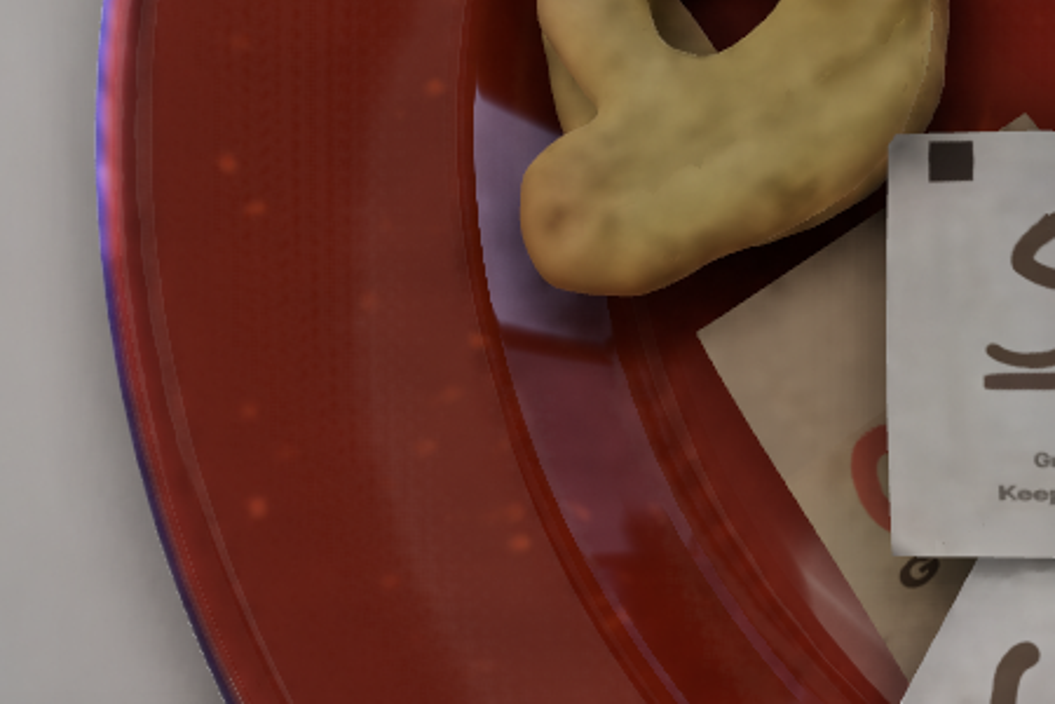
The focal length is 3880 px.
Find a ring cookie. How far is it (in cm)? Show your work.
Location: (795, 109)
Edges: (548, 77), (944, 77)
Apparent size = 944 - 548 = 396 px
Actual size ≈ 3.8 cm
Distance = focal length * actual size / apparent size = 3880 * 3.8 / 396 = 37.2 cm
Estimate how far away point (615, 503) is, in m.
0.365
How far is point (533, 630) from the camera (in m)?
0.356
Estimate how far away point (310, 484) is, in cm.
35.9
